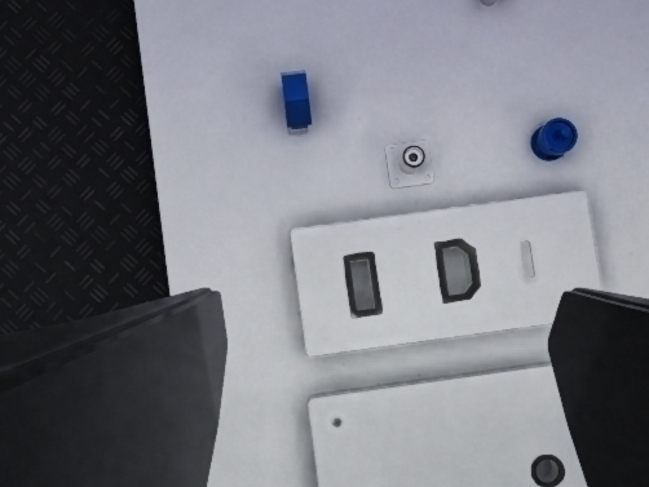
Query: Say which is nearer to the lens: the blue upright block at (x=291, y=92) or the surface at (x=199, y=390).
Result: the surface at (x=199, y=390)
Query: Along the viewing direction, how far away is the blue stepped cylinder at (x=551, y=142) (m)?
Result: 0.294 m
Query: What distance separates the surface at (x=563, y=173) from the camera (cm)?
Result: 30.7 cm
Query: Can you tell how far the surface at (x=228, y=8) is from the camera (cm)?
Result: 31.2 cm
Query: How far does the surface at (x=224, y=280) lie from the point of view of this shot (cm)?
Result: 30.3 cm
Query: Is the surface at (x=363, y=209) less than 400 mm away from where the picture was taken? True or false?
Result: true
